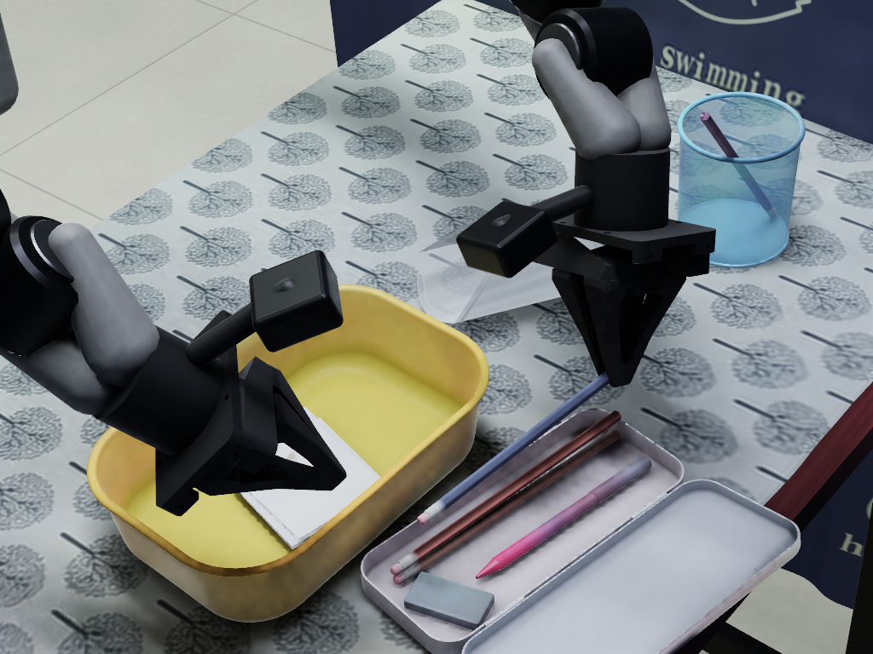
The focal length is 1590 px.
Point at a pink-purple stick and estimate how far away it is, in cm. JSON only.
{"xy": [630, 470], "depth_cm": 100.3}
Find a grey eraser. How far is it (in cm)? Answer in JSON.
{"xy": [455, 604], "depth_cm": 93.1}
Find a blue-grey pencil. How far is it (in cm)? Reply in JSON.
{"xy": [440, 504], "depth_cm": 91.9}
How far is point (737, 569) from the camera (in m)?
0.926
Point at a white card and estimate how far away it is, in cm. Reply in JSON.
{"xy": [274, 520], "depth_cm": 98.6}
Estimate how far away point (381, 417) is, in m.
1.065
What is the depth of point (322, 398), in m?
1.082
